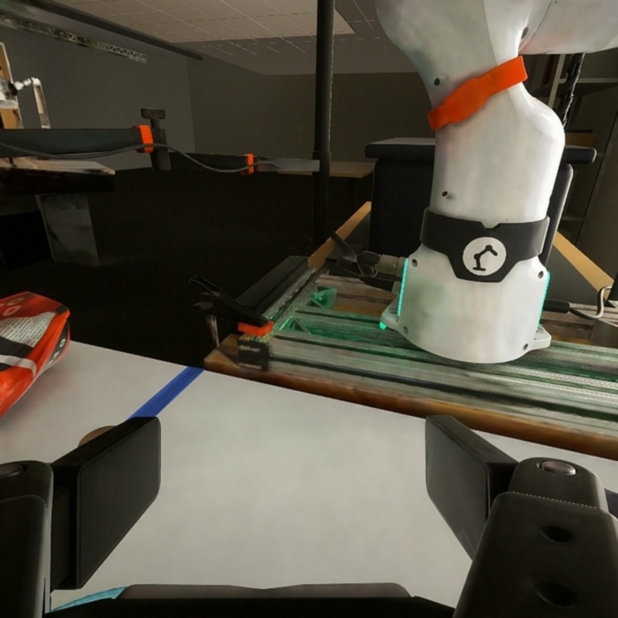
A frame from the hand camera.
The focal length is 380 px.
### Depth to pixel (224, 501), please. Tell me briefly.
The camera is 298mm from pixel (224, 501).

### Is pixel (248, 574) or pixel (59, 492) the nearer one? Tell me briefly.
That's pixel (59, 492).

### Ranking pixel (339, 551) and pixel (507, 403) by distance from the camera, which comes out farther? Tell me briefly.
Probably pixel (507, 403).

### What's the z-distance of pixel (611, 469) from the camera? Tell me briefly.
Estimated at 335mm.

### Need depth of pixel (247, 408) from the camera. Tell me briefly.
400mm from the camera.

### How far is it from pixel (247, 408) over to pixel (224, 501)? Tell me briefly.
roughly 112mm

